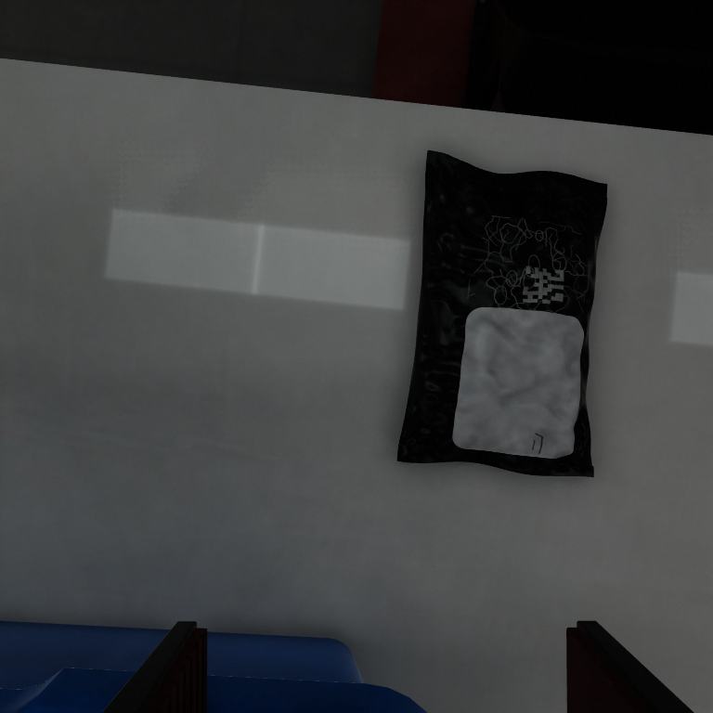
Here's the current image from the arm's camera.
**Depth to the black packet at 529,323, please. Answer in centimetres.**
The black packet at 529,323 sits about 20.2 cm away.

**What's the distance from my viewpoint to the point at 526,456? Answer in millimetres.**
Close to 210 mm.

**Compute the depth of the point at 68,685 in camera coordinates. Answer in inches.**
It's about 5.5 in away.

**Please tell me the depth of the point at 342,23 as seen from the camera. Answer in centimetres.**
Somewhere near 79.3 cm.

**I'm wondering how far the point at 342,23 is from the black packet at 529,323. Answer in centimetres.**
About 78.6 cm, straight-line.

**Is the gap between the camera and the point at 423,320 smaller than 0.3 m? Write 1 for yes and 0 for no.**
1

